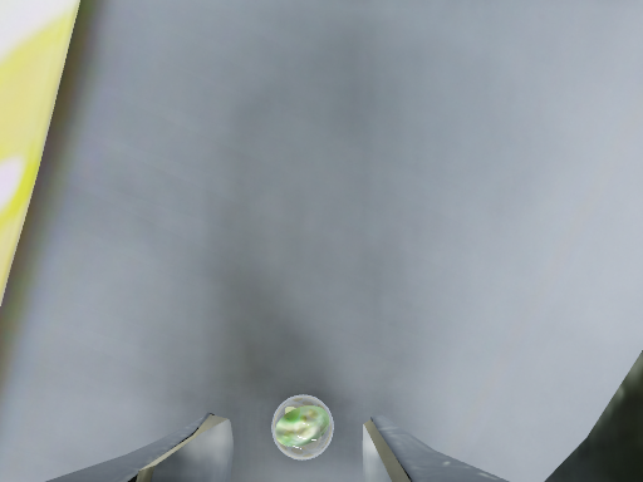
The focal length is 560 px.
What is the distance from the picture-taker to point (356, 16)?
0.11 m

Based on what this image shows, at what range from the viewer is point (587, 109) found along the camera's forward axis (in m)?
0.12

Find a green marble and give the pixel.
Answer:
[312,419]

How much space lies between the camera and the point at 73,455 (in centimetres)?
14.2

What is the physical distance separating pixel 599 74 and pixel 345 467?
10.9 cm

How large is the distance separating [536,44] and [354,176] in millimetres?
46

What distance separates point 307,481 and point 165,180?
0.08 meters

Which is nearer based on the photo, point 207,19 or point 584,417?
point 207,19

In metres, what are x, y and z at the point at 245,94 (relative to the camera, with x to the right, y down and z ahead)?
(-0.016, -0.031, 0.117)

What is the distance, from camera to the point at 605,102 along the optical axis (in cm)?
11.6

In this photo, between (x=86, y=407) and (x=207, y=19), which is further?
(x=86, y=407)

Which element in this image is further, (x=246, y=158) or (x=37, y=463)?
(x=37, y=463)

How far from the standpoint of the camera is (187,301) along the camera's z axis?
13.0 centimetres

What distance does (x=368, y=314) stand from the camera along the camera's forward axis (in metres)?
0.13

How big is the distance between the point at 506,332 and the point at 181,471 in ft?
0.27

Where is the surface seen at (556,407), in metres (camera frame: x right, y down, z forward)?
(0.057, 0.041, 0.136)

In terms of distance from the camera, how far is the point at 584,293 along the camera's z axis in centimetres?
12.8

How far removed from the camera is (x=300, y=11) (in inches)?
4.42
